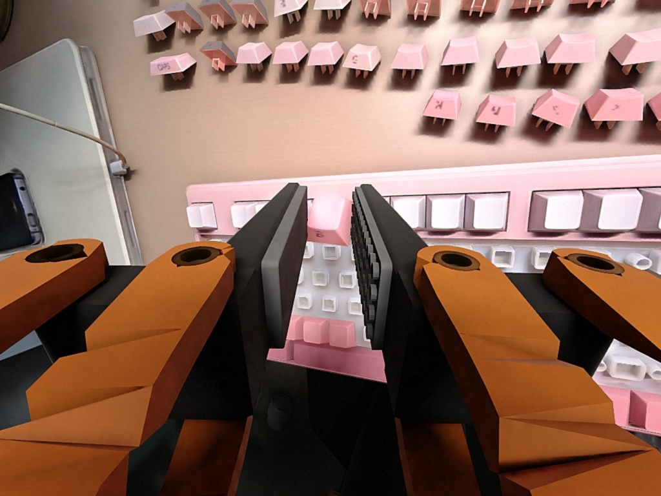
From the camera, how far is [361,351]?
0.610 ft

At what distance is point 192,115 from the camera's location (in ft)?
0.740

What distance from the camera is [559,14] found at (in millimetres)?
139

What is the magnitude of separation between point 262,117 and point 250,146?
0.88 inches

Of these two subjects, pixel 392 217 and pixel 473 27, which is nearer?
pixel 392 217

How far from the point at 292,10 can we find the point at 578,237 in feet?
0.655

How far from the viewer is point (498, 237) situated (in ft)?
0.464

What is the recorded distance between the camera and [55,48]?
0.794 ft

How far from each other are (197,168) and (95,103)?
0.375ft

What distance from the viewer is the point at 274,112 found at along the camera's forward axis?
201 mm

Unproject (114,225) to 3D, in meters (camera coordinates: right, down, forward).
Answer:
(-0.199, -0.021, 0.260)

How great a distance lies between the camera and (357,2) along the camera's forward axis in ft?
0.555

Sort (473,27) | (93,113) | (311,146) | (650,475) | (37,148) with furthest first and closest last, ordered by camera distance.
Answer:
(37,148) → (93,113) → (311,146) → (473,27) → (650,475)

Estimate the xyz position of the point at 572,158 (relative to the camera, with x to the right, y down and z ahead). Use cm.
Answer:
(12.7, -4.7, 14.8)

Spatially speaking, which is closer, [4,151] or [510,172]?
[510,172]

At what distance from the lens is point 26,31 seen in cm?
27.2

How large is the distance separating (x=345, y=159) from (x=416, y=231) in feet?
0.236
